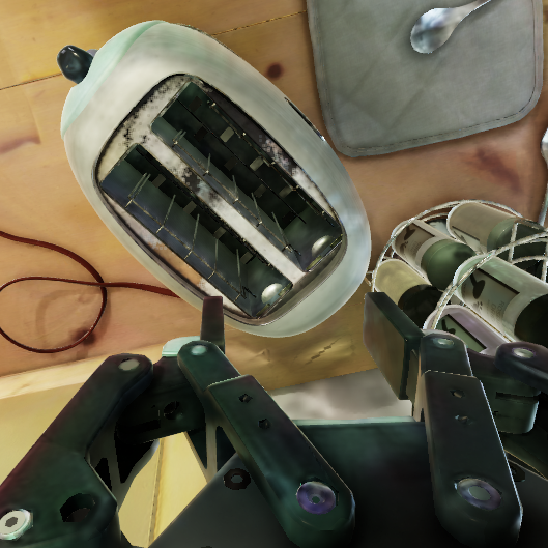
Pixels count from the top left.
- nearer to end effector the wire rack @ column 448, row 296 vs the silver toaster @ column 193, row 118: wire rack
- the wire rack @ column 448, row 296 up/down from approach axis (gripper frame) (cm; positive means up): -5.2
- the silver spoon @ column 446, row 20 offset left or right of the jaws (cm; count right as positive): +18.0
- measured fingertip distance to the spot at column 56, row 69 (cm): 37.0
